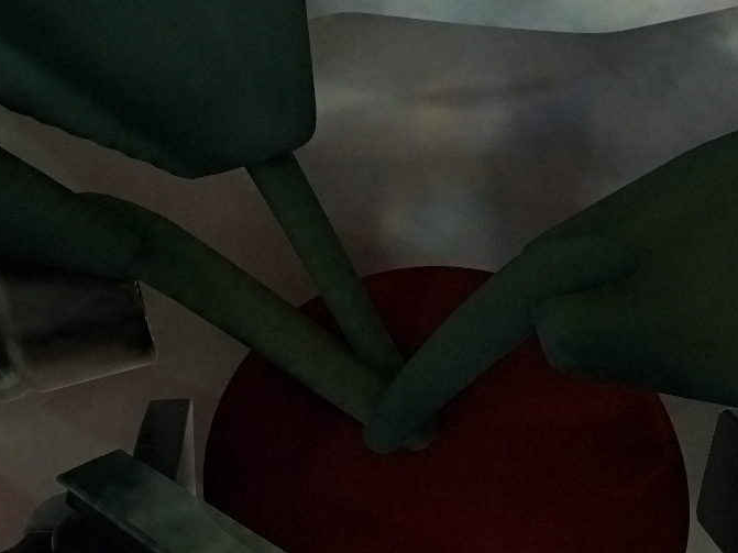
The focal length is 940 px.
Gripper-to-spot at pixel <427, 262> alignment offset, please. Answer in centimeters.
Correction is 0.2 cm left and 2.6 cm up.

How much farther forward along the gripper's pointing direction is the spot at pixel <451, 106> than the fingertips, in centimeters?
0.8 cm from the fingertips.

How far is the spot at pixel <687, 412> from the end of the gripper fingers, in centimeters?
It measures 4.8 cm.

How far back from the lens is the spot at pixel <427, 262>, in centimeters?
The camera is 17.2 cm from the spot at pixel <427, 262>.

